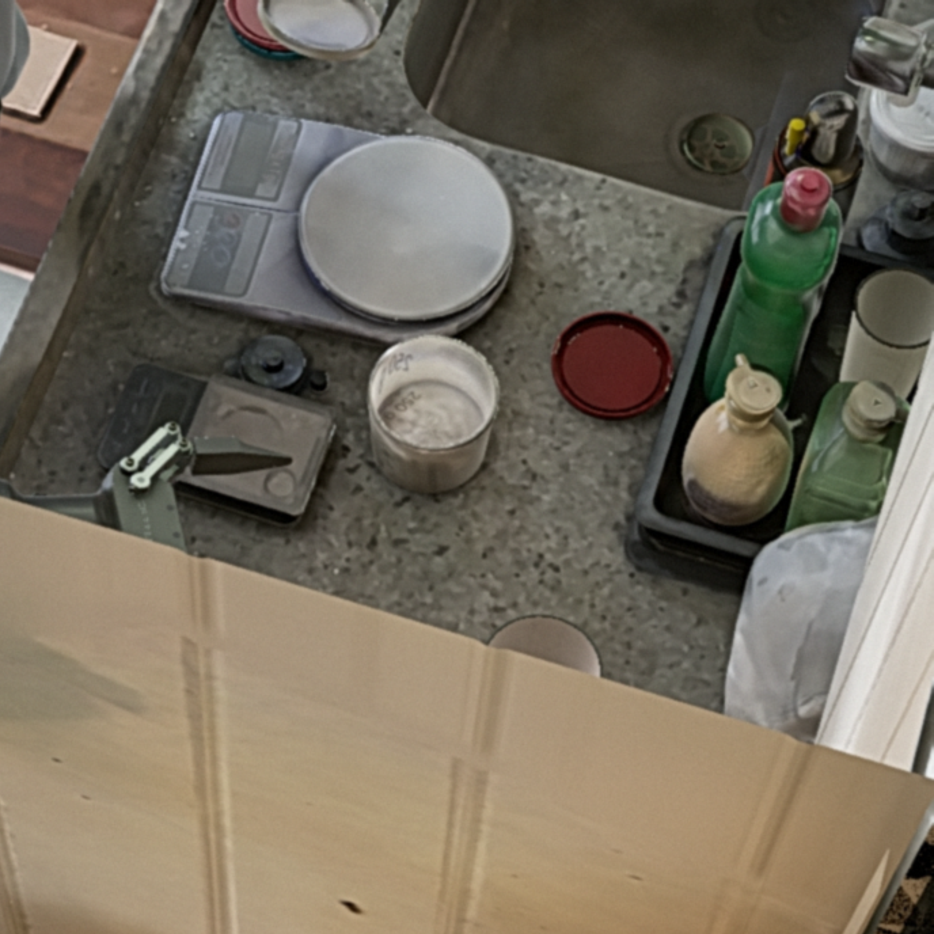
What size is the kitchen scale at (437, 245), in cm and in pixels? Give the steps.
Real size ≈ 22.9 cm
Edge pixels: (190, 191), (510, 267)
Size in pixels = √((510 - 190)² + (267 - 191)²) = 329 px
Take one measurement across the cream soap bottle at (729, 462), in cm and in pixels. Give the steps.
Real size ≈ 6.8 cm
Edge pixels: (684, 454), (790, 473)
Size in pixels = √((790 - 684)² + (473 - 454)²) = 108 px
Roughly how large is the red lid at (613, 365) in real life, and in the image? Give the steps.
Real size ≈ 8.2 cm
Edge pixels: (551, 365), (671, 365)
Size in pixels = 671 - 551 = 120 px
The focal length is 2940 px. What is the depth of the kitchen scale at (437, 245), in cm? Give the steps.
Depth = focal length × real size / size in pixels = 2940 × 22.9 / 329 = 204.6 cm
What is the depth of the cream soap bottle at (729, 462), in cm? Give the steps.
Depth = focal length × real size / size in pixels = 2940 × 6.8 / 108 = 185.1 cm
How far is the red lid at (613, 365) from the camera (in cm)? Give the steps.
Depth = focal length × real size / size in pixels = 2940 × 8.2 / 120 = 200.9 cm
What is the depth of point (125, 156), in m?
2.02
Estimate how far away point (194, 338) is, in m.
1.98
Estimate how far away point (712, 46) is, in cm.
236.4
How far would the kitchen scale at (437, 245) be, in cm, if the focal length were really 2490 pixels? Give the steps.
Depth = focal length × real size / size in pixels = 2490 × 22.9 / 329 = 173.3 cm
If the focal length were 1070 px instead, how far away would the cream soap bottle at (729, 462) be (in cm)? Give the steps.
Depth = focal length × real size / size in pixels = 1070 × 6.8 / 108 = 67.4 cm
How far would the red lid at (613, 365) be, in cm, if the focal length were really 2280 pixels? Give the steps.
Depth = focal length × real size / size in pixels = 2280 × 8.2 / 120 = 155.8 cm
